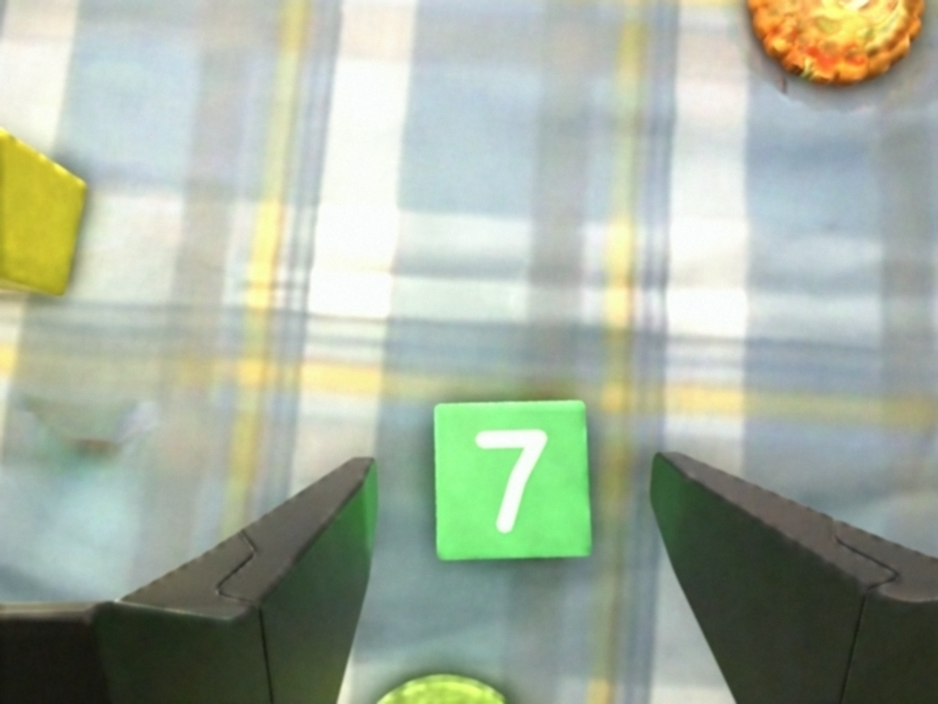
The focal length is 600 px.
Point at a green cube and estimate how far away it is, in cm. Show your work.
Pixel: (522, 466)
Opposite edges: (510, 402), (514, 557)
Apparent size = √((514 − 510)² + (557 − 402)²) = 155 px
Physical size ≈ 3.0 cm
Depth = focal length × physical size / apparent size = 600 × 3.0 / 155 = 11.6 cm
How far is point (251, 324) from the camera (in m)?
0.151
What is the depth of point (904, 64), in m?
0.162
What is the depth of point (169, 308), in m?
0.151
